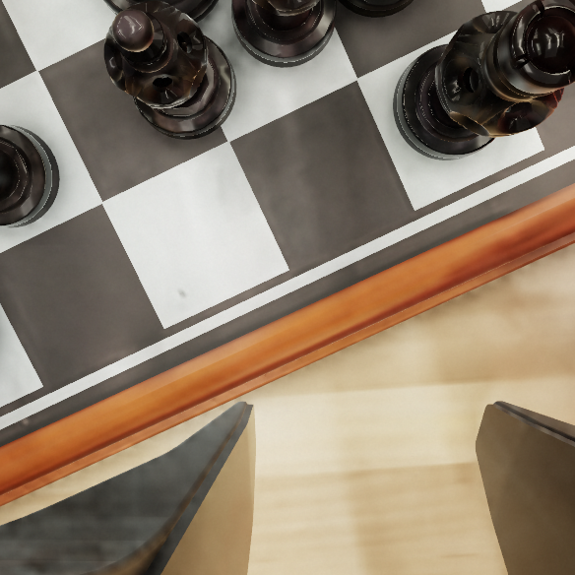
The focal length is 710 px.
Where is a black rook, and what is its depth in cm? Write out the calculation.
Location: (476, 81)
Edges: (471, 18), (520, 131)
Apparent size = sqrt((520 - 471)^2 + (131 - 18)^2) = 123 px
Real size: about 2.6 cm
Depth = focal length * real size / apparent size = 710 * 2.6 / 123 = 15.0 cm
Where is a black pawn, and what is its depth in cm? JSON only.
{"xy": [189, 95], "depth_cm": 15.7}
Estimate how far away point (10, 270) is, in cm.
20.3
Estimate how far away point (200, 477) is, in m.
0.065
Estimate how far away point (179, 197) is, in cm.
20.1
